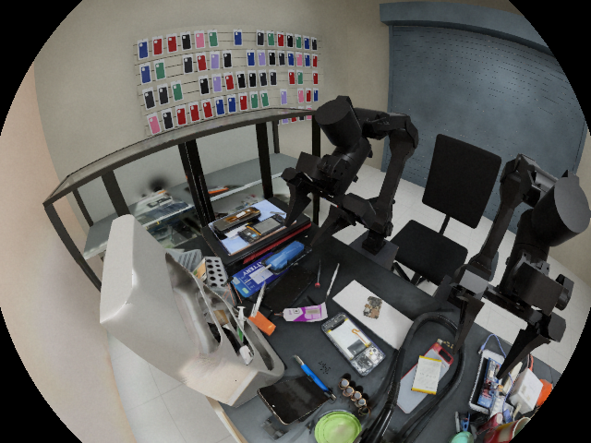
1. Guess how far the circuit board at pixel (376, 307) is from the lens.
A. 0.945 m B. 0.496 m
B. 0.496 m
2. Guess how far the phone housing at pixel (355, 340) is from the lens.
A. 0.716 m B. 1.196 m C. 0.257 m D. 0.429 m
D. 0.429 m
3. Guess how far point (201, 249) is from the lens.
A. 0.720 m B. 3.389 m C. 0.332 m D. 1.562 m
A. 0.720 m
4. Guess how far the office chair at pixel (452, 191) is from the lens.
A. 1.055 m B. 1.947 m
A. 1.055 m
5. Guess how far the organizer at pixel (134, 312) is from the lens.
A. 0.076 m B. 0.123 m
B. 0.123 m
